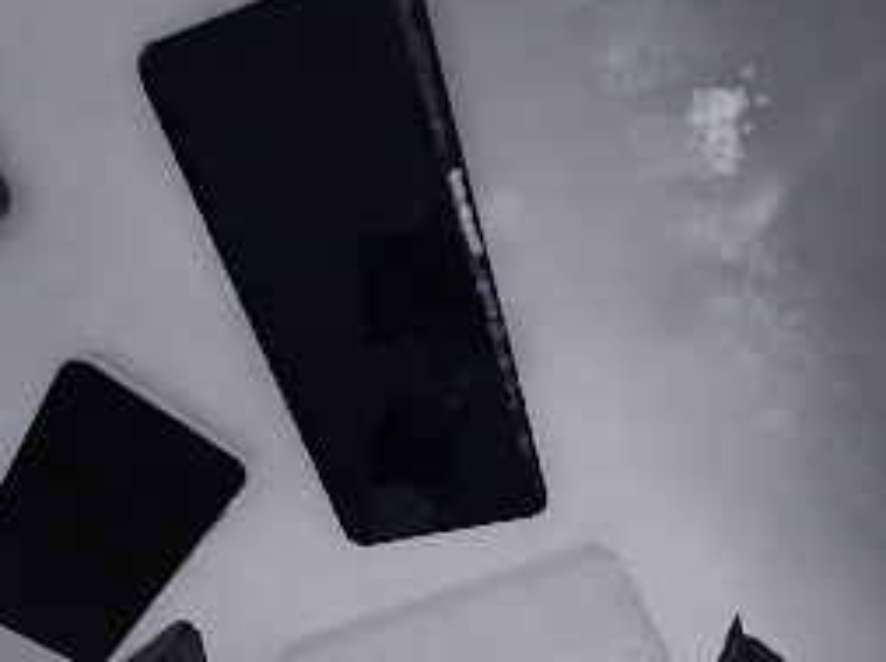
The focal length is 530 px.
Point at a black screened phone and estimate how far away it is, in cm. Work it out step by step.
Position in the image: (152, 478)
Edge pixels: (10, 469), (192, 560)
Size in the image = sqrt((192 - 10)^2 + (560 - 469)^2) = 203 px
Physical size ≈ 7.1 cm
Distance = focal length * physical size / size in the image = 530 * 7.1 / 203 = 18.5 cm
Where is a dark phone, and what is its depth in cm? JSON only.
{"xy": [330, 141], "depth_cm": 13.6}
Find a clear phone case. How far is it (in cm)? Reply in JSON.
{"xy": [579, 625], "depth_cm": 21.0}
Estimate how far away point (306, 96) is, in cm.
13.2
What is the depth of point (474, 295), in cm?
15.0
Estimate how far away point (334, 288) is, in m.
0.152
